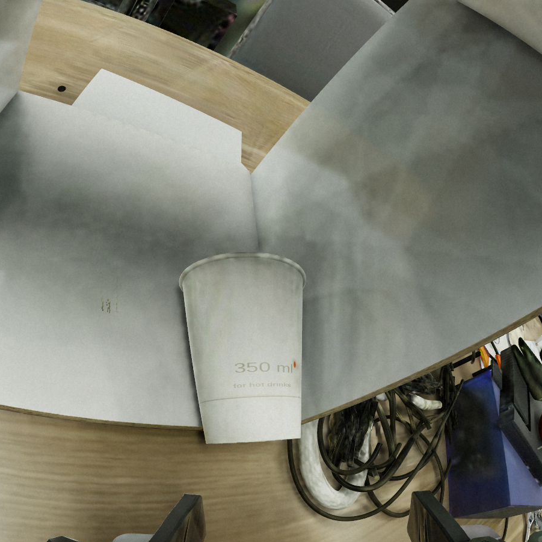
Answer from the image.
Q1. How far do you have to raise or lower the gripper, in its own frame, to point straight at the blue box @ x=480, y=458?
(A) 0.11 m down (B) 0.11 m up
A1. (A) 0.11 m down

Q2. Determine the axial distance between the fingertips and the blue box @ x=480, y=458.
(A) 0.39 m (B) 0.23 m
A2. (B) 0.23 m

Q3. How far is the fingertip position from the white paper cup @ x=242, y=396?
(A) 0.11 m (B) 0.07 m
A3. (B) 0.07 m

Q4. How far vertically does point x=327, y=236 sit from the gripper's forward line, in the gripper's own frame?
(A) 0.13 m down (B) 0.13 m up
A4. (B) 0.13 m up

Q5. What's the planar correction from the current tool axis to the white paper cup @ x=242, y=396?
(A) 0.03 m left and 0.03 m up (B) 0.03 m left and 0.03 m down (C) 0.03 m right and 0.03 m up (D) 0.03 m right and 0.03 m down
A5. (A) 0.03 m left and 0.03 m up

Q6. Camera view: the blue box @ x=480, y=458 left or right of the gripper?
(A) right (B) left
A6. (A) right

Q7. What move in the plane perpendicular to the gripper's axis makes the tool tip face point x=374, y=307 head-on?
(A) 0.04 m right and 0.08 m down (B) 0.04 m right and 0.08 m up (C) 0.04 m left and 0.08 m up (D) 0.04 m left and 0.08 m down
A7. (B) 0.04 m right and 0.08 m up

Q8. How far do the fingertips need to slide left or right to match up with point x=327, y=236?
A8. 0.02 m right.

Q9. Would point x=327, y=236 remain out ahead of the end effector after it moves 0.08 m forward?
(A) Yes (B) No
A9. (A) Yes

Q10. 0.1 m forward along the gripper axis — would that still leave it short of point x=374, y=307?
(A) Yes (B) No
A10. (B) No

